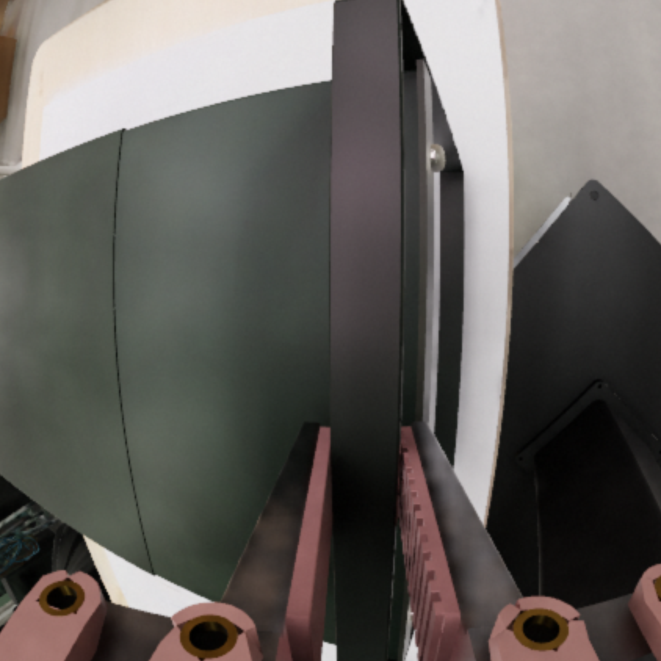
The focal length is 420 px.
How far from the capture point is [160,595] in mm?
489

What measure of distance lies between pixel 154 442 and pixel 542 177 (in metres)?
0.867

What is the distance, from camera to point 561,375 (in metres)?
0.529

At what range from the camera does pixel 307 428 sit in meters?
0.094

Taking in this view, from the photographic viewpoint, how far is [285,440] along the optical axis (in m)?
0.133

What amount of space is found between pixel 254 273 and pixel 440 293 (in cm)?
14.8

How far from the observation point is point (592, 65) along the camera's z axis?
65.1cm

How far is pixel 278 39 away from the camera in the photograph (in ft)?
0.857

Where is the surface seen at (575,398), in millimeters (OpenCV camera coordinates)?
(347, 101, 527)

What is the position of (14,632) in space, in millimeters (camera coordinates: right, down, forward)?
(-34, 32, 28)

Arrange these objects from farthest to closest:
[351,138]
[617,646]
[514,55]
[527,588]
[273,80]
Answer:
1. [514,55]
2. [527,588]
3. [273,80]
4. [351,138]
5. [617,646]

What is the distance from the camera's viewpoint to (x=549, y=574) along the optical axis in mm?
317

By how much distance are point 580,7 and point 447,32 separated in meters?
0.811

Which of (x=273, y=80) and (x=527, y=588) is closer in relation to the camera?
(x=273, y=80)

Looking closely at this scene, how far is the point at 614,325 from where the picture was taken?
0.485 metres

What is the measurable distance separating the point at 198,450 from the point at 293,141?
0.113m

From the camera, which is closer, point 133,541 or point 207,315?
point 207,315

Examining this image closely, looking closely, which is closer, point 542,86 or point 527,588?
point 527,588

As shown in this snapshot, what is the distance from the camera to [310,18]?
0.248 metres

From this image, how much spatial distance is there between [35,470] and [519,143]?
932 mm

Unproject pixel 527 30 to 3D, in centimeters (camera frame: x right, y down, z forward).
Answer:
(42.2, -65.5, 68.7)

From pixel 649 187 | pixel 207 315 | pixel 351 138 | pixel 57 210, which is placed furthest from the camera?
pixel 649 187
